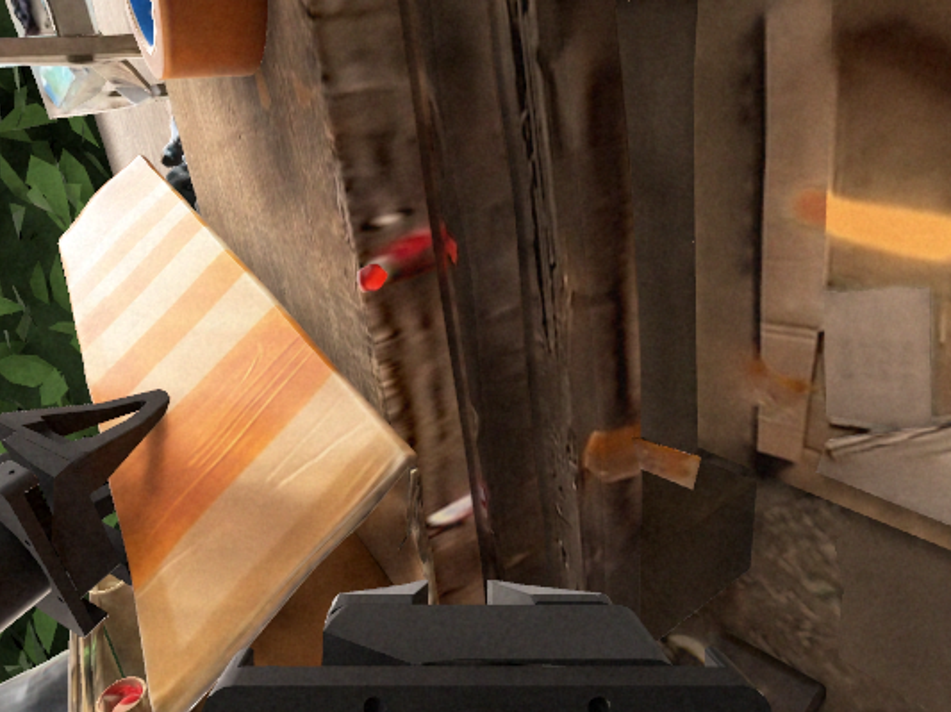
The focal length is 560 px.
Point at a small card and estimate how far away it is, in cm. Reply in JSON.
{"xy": [876, 357], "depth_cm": 32.4}
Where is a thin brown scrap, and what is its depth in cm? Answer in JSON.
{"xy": [418, 518], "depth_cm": 22.1}
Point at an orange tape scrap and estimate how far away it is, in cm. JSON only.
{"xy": [687, 466], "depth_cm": 29.4}
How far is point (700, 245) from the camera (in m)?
0.397
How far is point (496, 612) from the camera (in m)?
0.125
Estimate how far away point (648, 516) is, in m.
0.405
